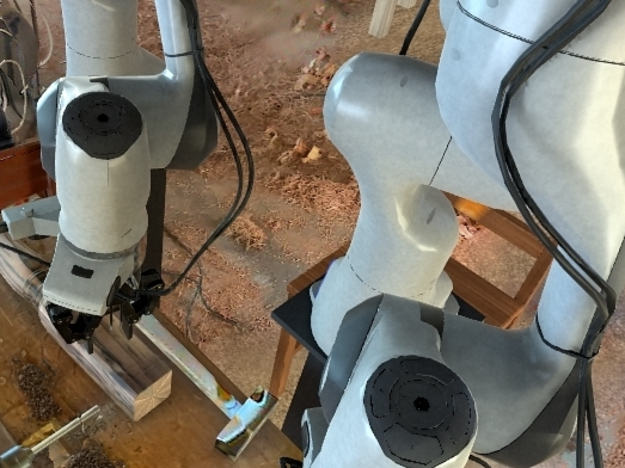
Operator: Checking: how far is the long metal bar at pixel <237, 436> from my camera right now?
Robot: about 86.0cm
Operator: Checking: how far is the point at <47, 331> from my camera right now?
Robot: about 93.6cm
Operator: Checking: how far is the point at <171, 111> from my camera right now?
Robot: about 66.1cm
Operator: Checking: how far is the point at <16, 246> from my camera right now?
Robot: about 96.7cm
Operator: Checking: how far is the point at <116, 331> from my camera right now?
Robot: about 89.2cm
Operator: Checking: how far is the point at <96, 379> from my camera right now?
Robot: about 89.0cm
Operator: Distance from camera to the point at <165, 112>: does it exceed 28cm? Return a boolean.
Robot: true
